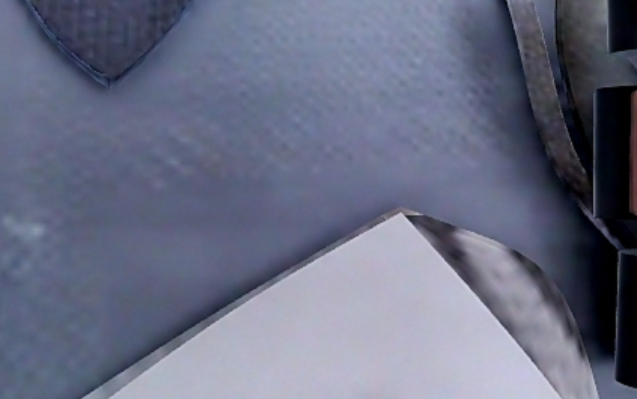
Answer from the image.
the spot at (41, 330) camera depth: 124 mm
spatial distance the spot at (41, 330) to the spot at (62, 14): 57 mm
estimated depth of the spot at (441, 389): 133 mm
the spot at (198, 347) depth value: 124 mm
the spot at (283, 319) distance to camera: 130 mm
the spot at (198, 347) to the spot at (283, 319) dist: 15 mm
